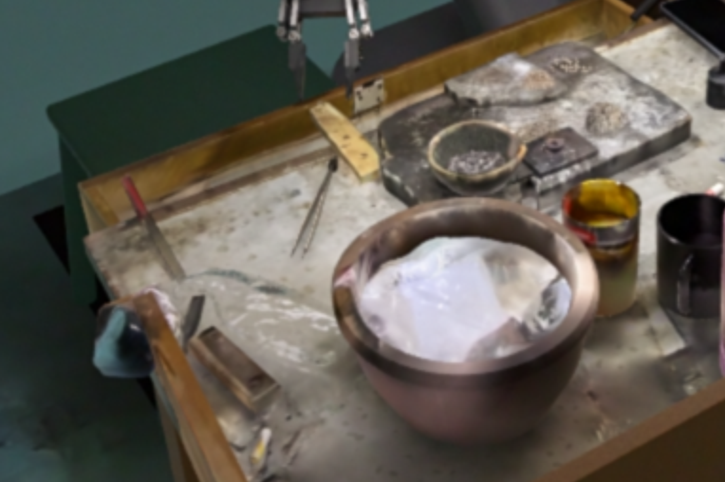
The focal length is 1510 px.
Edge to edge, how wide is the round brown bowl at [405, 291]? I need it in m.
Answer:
about 0.23 meters
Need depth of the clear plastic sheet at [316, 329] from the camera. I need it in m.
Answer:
about 1.41 meters
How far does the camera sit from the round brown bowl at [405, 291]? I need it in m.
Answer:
about 1.35 meters
